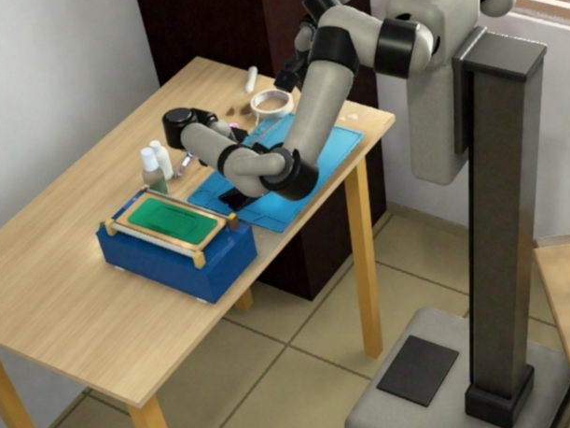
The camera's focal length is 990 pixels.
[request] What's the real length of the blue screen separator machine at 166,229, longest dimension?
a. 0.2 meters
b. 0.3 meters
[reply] b.
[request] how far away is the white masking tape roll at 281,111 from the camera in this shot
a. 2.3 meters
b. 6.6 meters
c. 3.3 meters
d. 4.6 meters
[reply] a.
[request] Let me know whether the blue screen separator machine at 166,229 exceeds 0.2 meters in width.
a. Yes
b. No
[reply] b.
